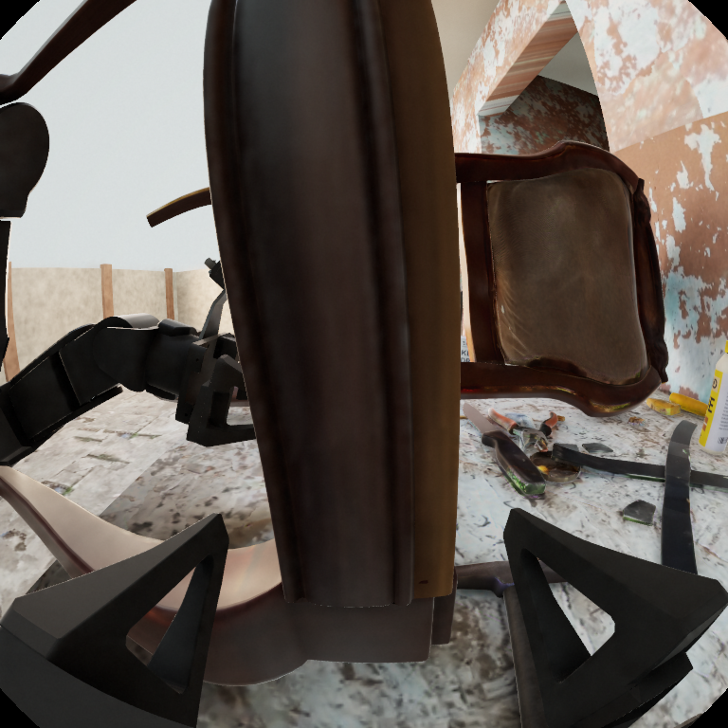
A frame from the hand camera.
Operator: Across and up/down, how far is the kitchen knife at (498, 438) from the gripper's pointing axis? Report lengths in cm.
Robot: 18.7 centimeters right; 14.1 centimeters down
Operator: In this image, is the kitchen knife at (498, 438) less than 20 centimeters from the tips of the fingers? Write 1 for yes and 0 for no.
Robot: 0
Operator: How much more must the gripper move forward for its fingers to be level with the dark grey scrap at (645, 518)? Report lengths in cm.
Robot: 8.5 centimeters
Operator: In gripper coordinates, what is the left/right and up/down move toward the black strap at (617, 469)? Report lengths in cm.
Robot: 32.0 centimeters right; 14.0 centimeters down
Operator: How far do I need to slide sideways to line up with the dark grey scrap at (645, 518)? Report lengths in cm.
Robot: 28.4 centimeters right
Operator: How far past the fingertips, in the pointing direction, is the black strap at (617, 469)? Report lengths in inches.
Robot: 7.1 inches
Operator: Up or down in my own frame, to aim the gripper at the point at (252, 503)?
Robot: down
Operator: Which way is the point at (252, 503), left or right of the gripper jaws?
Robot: left
